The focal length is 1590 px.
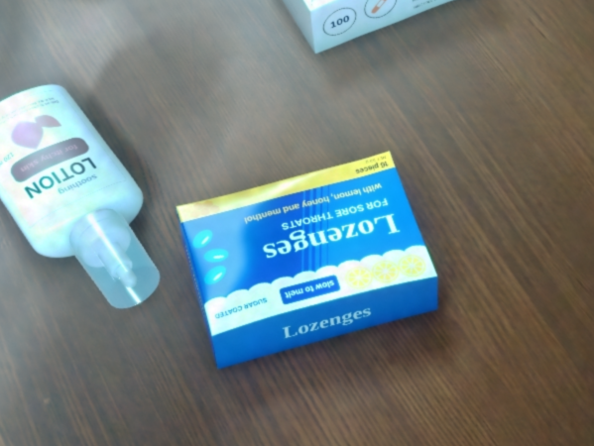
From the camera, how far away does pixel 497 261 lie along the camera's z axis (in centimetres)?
80.3

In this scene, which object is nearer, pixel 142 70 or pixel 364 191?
pixel 364 191

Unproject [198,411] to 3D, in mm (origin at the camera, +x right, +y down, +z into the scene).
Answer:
(-47, 91, 766)

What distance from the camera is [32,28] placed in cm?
92.1

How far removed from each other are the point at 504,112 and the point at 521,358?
0.504 feet

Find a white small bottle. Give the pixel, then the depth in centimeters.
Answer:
(77,177), 81.4 centimeters

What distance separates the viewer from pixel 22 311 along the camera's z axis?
2.647 ft

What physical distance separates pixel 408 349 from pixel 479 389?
1.60 inches

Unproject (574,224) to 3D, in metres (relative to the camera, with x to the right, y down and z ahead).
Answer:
(0.142, 0.001, 0.812)

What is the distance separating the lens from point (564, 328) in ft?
2.549

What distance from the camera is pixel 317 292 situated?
2.497ft

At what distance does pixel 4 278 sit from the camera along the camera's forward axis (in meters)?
0.819

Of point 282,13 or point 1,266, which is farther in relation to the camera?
point 282,13

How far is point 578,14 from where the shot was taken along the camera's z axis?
35.26 inches

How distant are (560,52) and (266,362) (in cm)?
25.1

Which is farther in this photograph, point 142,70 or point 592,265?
point 142,70

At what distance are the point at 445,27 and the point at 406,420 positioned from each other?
0.251 meters

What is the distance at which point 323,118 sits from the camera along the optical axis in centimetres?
86.5
